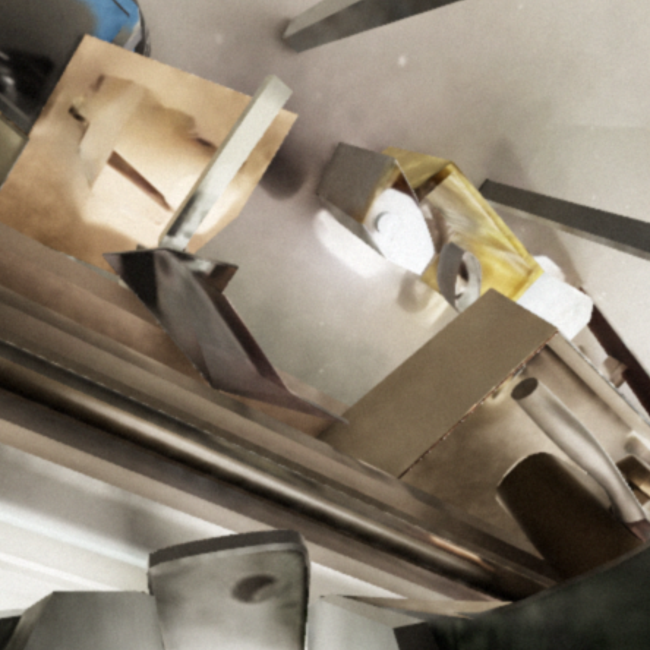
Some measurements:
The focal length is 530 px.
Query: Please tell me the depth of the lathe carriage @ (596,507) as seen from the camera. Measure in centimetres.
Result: Roughly 25.8 centimetres
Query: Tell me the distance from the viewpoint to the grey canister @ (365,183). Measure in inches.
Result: Roughly 39.3 inches
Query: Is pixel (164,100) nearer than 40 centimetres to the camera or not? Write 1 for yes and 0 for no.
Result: 0
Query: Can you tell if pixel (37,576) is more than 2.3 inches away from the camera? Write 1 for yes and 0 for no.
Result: 1
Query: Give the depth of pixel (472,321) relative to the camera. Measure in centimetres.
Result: Roughly 36.2 centimetres
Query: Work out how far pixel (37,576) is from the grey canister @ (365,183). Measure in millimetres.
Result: Roughly 938 millimetres
